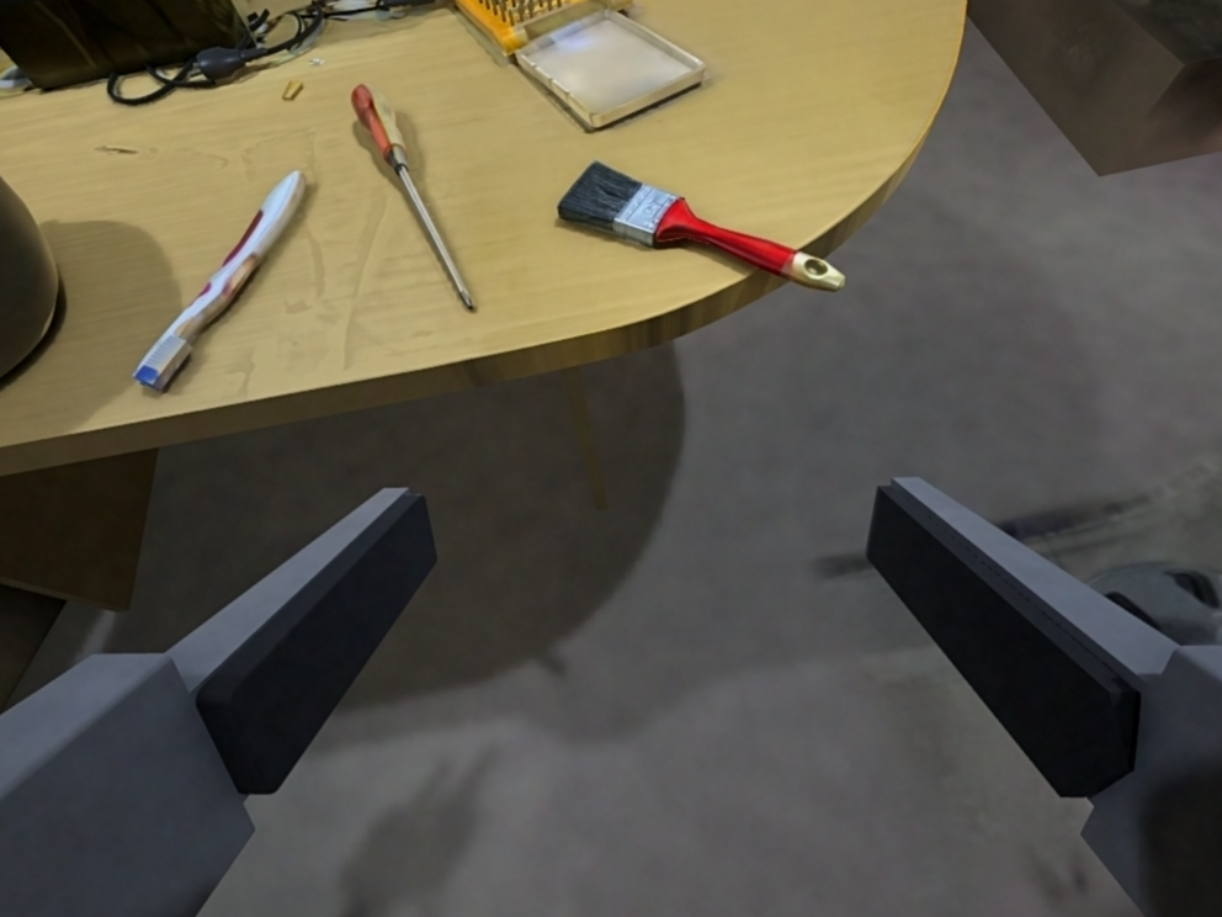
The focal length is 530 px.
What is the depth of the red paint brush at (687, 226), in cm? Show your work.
Actual size ≈ 18.3 cm
Edge pixels: (571, 187), (843, 279)
Apparent size = sqrt((843 - 571)^2 + (279 - 187)^2) = 287 px
Distance from the camera = focal length * actual size / apparent size = 530 * 18.3 / 287 = 33.8 cm
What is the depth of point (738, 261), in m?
0.327
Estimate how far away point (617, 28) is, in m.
0.437
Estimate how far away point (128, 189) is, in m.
0.400
